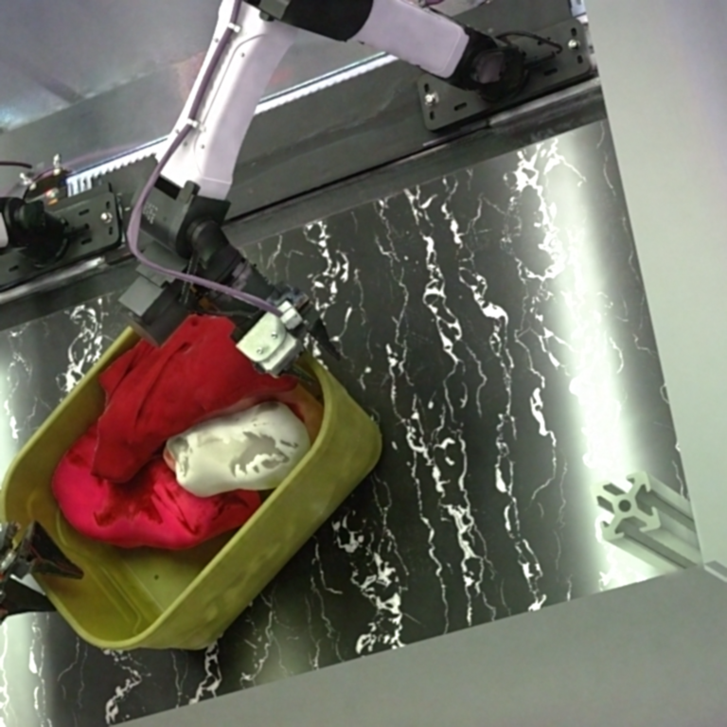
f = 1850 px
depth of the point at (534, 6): 2.07 meters.
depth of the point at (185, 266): 1.77 meters.
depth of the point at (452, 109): 2.08 meters.
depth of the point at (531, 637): 1.01 meters.
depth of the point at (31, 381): 2.26 meters.
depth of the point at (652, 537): 0.91 meters.
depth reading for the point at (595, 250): 1.98 meters.
